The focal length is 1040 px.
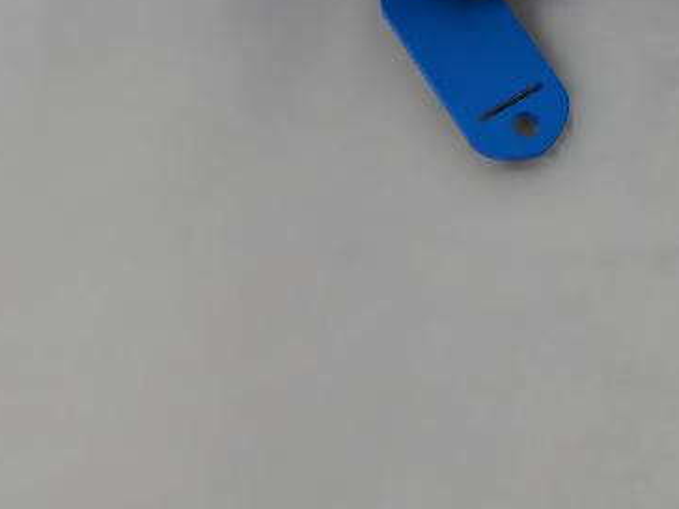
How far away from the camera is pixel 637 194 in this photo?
0.634 ft

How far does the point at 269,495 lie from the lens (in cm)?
21.5

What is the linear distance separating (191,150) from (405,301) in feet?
0.277

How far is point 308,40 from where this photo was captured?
0.858ft

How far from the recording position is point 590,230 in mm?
196

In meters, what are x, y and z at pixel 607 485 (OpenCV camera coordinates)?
(0.046, 0.040, 0.175)

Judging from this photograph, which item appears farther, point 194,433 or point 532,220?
point 194,433

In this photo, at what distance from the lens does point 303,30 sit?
26.4cm

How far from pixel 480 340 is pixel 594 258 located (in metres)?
0.027

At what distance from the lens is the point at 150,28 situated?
0.300 metres

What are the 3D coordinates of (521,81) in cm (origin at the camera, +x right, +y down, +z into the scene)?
(3.6, -3.5, 20.8)

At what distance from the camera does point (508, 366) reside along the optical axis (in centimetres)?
19.5

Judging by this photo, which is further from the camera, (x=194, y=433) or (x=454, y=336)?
(x=194, y=433)

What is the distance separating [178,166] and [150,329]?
4.4 centimetres

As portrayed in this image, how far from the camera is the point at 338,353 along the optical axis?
0.718 ft

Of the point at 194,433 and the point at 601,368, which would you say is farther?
the point at 194,433

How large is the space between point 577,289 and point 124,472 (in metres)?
0.114
